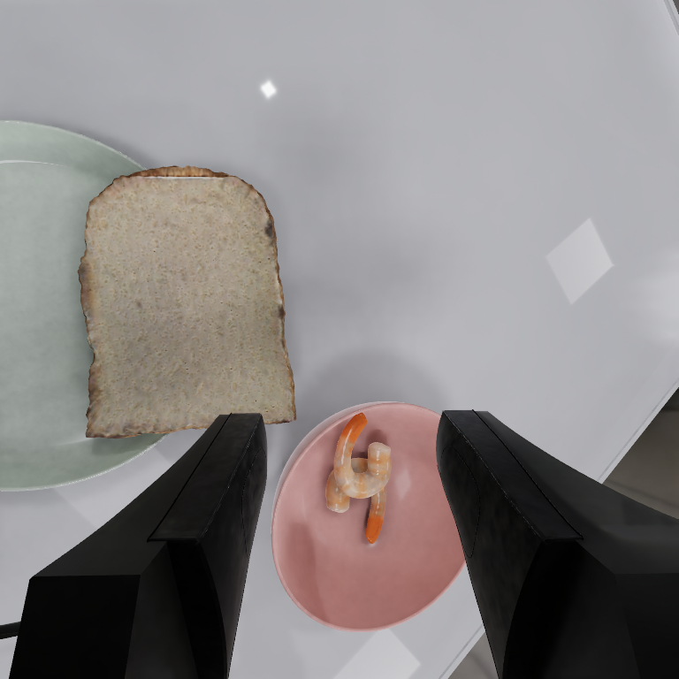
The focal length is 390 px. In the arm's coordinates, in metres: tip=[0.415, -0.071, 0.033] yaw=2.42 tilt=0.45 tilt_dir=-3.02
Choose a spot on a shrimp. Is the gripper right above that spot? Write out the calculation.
Shrimp: pixel (377, 469)
Spot straight below the gripper: (290, 388)
Error right in the picture ≈ 0.058 m
Error up in the picture ≈ -0.058 m
Picture right, in the arm's axes = (cos(yaw), sin(yaw)) = (cos(2.42), sin(2.42)) = (-0.751, 0.661)
Picture up, in the arm's axes = (-sin(yaw), cos(yaw)) = (-0.661, -0.751)
Move = error right × picture right + error up × picture up = 0.058 × (-0.751, 0.661) + (-0.058) × (-0.661, -0.751) = (-0.005, 0.082) m
New position = tip + move = (0.415, -0.071) + (-0.005, 0.082) = (0.410, 0.011) m
Distance to move = √((-0.005)² + 0.082²) = 0.082 m
Lined up (within 0.02 m)? 0.082 ≥ 0.02, so no
